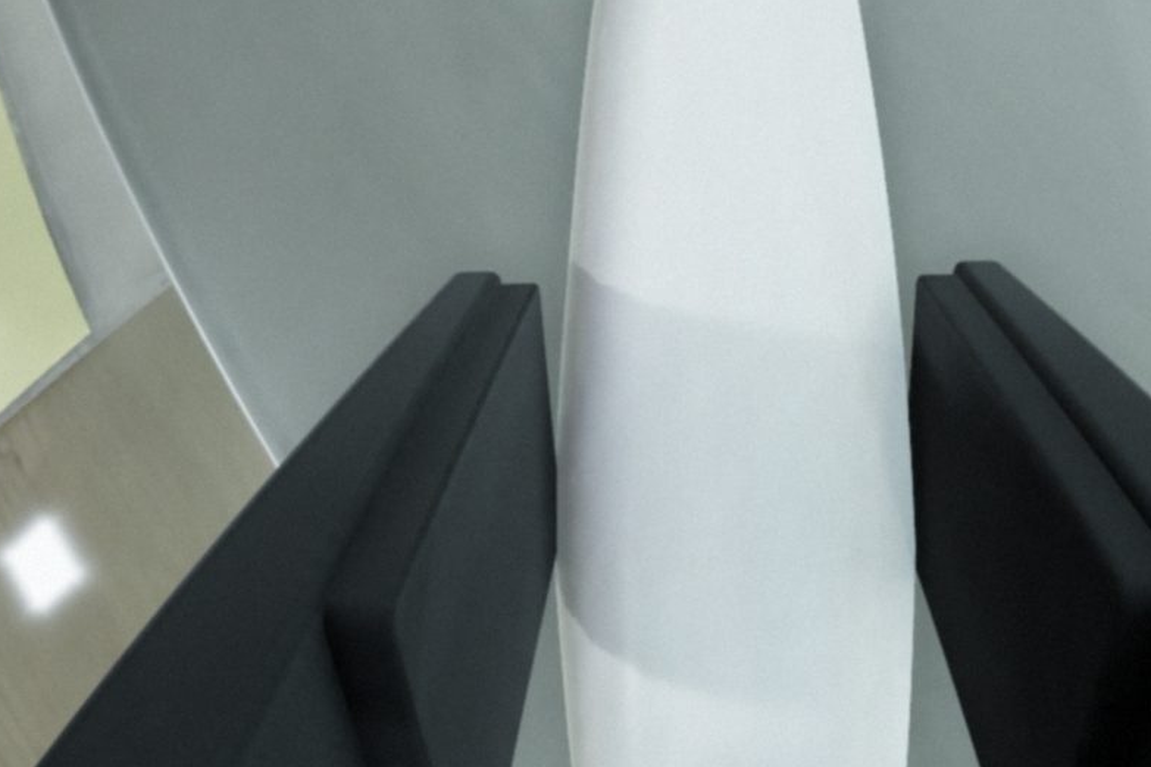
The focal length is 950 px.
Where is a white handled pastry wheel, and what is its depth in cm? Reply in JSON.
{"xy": [696, 387], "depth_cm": 7.0}
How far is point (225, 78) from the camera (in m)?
0.117
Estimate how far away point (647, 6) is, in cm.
7.5
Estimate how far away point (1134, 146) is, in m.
0.116
